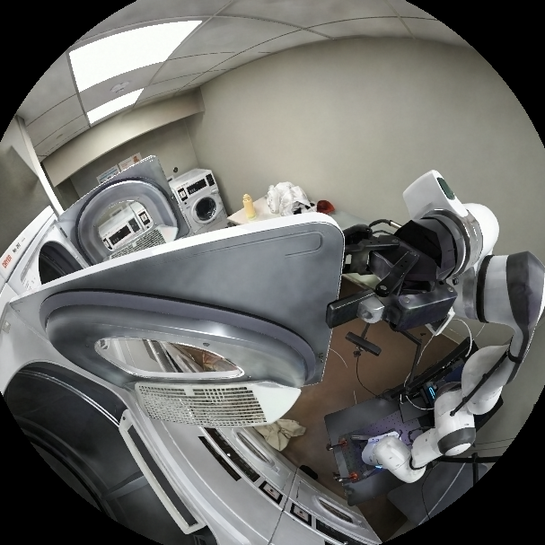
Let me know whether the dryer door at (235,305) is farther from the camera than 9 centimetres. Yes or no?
yes
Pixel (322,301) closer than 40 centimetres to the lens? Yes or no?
yes
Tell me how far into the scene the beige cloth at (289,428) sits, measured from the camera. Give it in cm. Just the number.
137.0
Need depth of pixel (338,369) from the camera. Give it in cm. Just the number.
176.3
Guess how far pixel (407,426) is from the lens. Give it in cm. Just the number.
72.5
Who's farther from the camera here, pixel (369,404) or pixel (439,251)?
pixel (369,404)
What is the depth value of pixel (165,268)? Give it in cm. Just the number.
13.9
